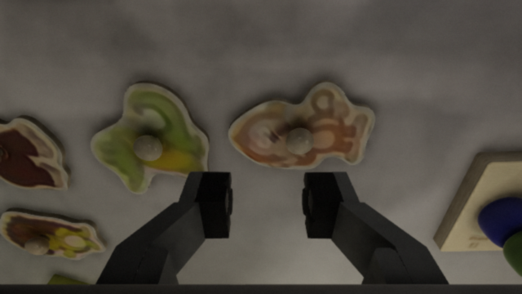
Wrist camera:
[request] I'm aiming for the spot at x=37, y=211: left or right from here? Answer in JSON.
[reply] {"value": "left"}
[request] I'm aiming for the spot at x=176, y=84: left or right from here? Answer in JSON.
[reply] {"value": "left"}
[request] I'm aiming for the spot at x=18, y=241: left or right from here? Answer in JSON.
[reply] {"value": "left"}
